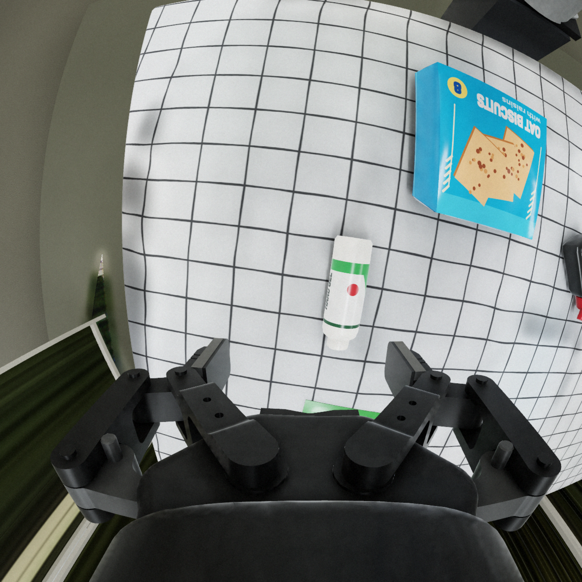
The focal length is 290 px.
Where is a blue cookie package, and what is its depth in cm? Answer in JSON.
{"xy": [479, 161], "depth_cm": 19.4}
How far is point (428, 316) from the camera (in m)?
0.27
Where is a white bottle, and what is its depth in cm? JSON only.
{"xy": [355, 265], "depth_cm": 23.1}
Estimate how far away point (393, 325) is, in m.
0.28
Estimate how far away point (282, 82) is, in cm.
23.0
